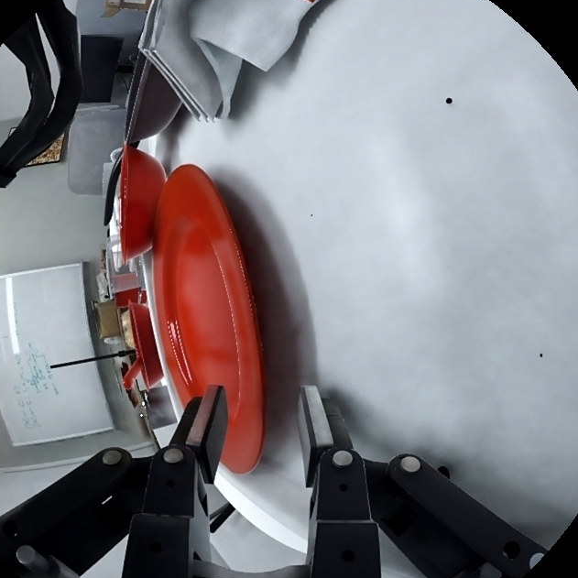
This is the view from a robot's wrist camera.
### So how far away from us is the red plate at x=196, y=232 in this picture? Answer in m. Digits only.
0.19

### Which is the closer of the two, pixel x=320, y=318 or pixel x=188, y=392?
pixel x=320, y=318

### Please report the distance between the lens and the red bowl at x=143, y=190. Answer in m. Digits only.
0.23

